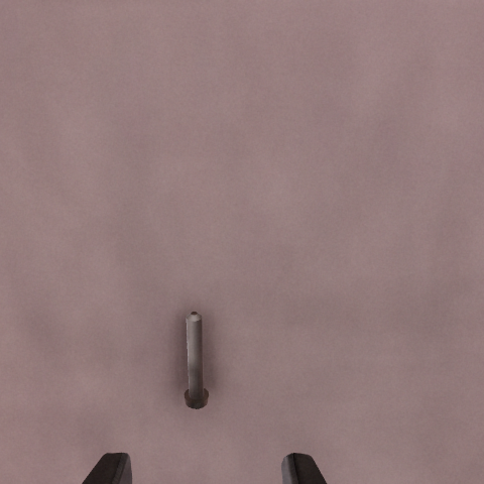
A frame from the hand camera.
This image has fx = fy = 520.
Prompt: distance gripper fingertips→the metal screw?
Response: 3 cm

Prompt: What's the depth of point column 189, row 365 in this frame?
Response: 13 cm

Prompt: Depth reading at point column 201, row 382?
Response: 13 cm

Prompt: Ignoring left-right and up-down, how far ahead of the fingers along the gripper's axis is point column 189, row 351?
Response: 3 cm

